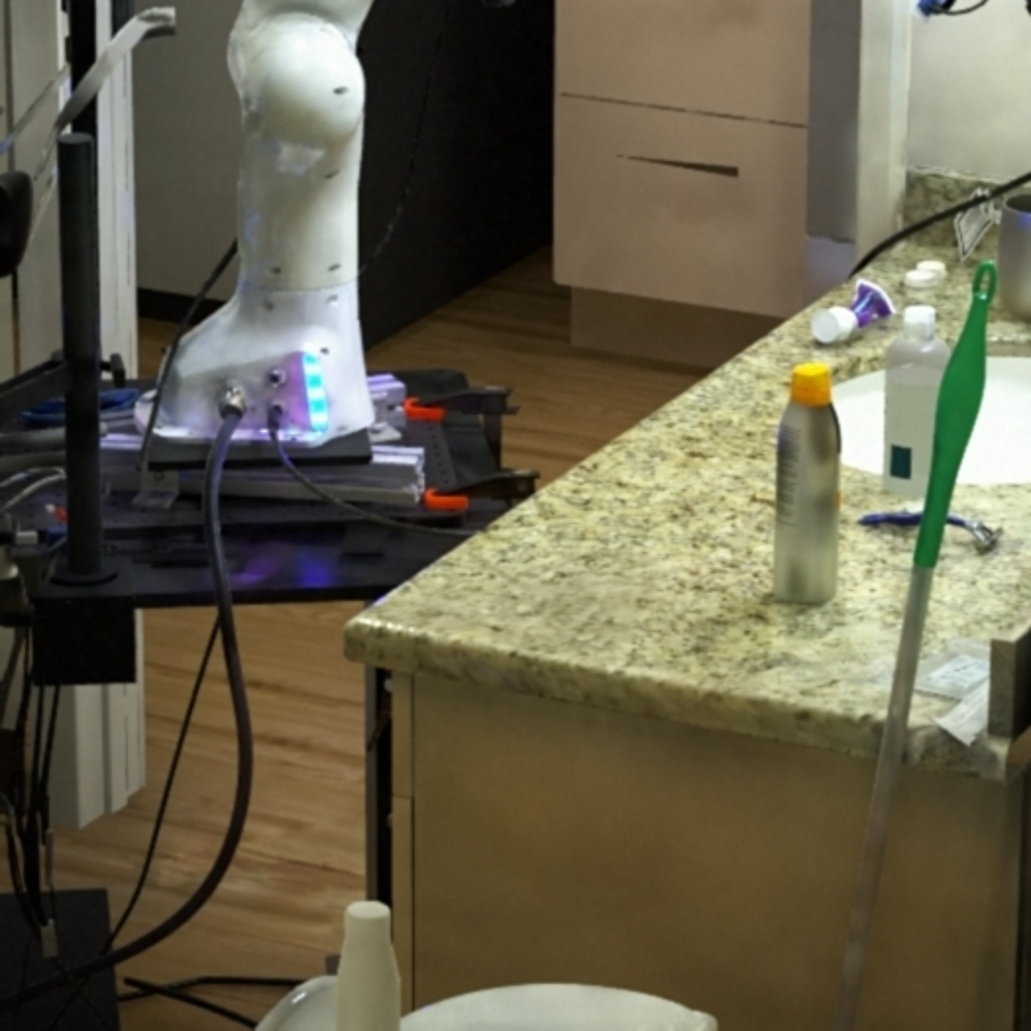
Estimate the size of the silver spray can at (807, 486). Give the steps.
True size ≈ 16.5 cm
Edges: (804, 604), (810, 406)
Size in pixels = √((810 - 804)² + (604 - 406)²) = 198 px
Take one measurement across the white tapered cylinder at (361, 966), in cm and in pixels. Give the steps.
True size ≈ 3.4 cm
Edges: (340, 966), (396, 966)
Size in pixels = 396 - 340 = 56 px
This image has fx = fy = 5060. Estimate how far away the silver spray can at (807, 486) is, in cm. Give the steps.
Distance from the camera = focal length · true size / size in pixels = 5060 · 16.5 / 198 = 421.7 cm
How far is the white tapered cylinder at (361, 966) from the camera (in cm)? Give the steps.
Distance from the camera = focal length · true size / size in pixels = 5060 · 3.4 / 56 = 307.2 cm
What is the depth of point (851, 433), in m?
4.700
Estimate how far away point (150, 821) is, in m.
5.751
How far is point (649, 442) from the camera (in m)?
4.459
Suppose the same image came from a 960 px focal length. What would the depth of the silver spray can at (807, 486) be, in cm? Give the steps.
Distance from the camera = focal length · true size / size in pixels = 960 · 16.5 / 198 = 80.0 cm
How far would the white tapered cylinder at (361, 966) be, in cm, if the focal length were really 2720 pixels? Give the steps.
Distance from the camera = focal length · true size / size in pixels = 2720 · 3.4 / 56 = 165.1 cm
